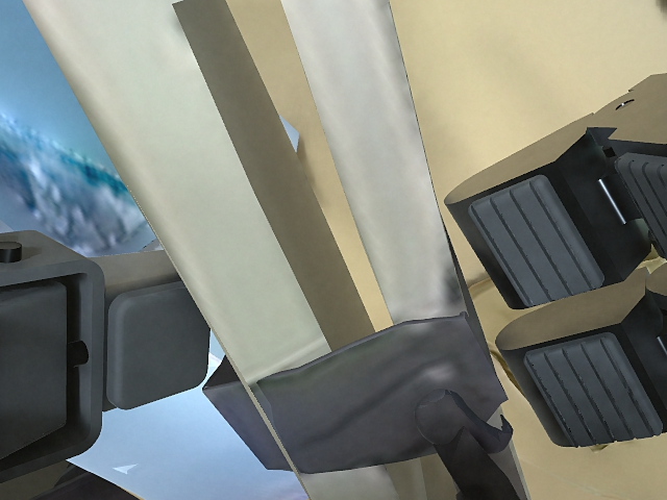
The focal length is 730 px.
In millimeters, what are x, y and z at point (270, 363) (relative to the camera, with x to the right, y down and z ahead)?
(-10, 19, 121)

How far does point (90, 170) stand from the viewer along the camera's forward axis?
302 mm

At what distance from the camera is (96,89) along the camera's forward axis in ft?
0.31

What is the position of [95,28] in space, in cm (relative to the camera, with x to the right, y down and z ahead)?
(-2.9, -2.7, 9.0)

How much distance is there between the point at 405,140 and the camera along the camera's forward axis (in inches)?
3.96

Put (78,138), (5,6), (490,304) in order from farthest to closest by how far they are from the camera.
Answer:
(490,304), (78,138), (5,6)

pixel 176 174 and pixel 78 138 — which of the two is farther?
pixel 78 138

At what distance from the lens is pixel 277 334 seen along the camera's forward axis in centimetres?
11.8

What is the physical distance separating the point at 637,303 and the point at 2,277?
0.10 meters

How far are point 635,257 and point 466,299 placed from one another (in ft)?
0.10

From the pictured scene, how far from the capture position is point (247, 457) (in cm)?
38.2

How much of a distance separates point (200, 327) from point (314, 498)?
0.145 feet

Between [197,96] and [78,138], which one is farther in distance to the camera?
[78,138]

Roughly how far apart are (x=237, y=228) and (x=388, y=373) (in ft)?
0.12

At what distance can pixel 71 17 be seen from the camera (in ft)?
0.29

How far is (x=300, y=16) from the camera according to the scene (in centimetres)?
9.0

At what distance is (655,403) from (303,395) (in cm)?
5.9

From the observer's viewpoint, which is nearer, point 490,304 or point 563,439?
point 563,439

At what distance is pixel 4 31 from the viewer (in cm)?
27.1

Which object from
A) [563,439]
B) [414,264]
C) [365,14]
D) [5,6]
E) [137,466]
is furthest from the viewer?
[137,466]

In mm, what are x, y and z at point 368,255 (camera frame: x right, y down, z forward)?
(5, 1, 111)

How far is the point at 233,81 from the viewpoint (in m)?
0.12

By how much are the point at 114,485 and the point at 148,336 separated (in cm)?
66.9
